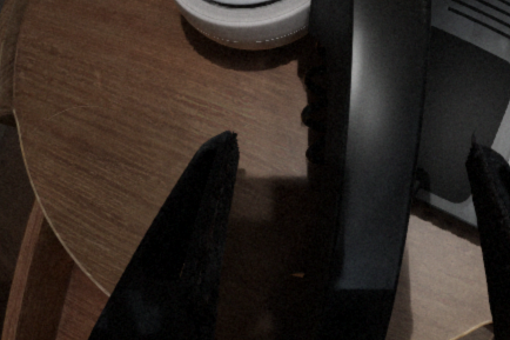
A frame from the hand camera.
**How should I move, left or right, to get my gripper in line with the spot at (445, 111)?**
Right, that's it.

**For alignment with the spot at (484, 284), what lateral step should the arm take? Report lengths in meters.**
Roughly 0.073 m right for the spot at (484, 284).

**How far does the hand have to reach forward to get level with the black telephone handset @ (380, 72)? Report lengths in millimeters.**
28 mm from the fingertips.

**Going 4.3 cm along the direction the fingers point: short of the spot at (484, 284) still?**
No

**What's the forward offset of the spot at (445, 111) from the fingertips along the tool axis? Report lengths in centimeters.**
Roughly 5.0 cm.

